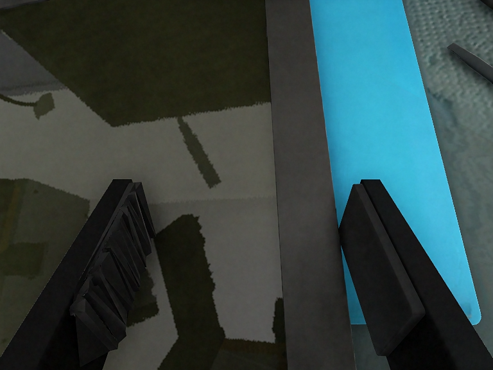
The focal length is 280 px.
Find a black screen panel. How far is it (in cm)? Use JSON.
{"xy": [315, 268], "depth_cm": 10.5}
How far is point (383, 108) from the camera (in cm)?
14.2
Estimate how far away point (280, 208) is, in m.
0.114
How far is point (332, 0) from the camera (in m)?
0.168
